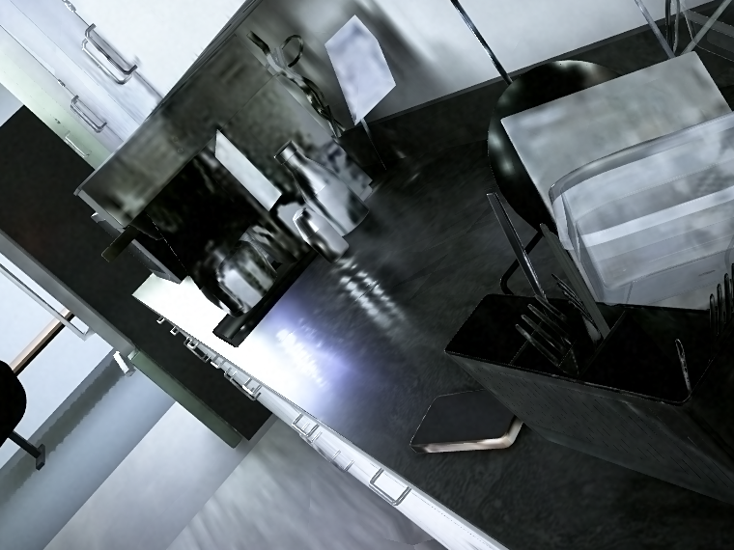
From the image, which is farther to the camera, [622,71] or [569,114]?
[622,71]

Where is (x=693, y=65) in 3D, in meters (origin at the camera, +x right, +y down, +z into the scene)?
(0.262, -0.168, 0.650)

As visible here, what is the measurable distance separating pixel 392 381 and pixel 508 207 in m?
0.32

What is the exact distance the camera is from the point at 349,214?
1690mm

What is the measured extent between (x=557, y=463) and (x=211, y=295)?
3.837 feet

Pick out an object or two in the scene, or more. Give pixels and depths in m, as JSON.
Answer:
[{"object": "steel bottle", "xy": [347, 213], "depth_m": 1.688}, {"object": "utensil", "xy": [578, 278], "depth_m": 0.446}, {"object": "phone", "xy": [471, 417], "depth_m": 0.821}, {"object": "fork", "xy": [580, 352], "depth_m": 0.475}, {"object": "silver metallic container", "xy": [331, 241], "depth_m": 1.605}]

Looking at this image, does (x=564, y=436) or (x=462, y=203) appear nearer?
(x=564, y=436)

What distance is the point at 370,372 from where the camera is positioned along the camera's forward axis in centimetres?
111.4

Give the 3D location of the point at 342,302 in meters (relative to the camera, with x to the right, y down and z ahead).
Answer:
(-0.043, 0.048, 1.416)

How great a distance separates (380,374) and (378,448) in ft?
0.52

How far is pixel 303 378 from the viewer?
4.211ft

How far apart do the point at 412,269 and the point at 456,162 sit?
0.33m

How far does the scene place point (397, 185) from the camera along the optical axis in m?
1.71

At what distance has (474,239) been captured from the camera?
118.8cm

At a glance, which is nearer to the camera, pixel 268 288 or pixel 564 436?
pixel 564 436

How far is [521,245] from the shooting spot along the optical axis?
53.3cm

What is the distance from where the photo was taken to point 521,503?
2.270 feet

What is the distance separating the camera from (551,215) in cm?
60.1
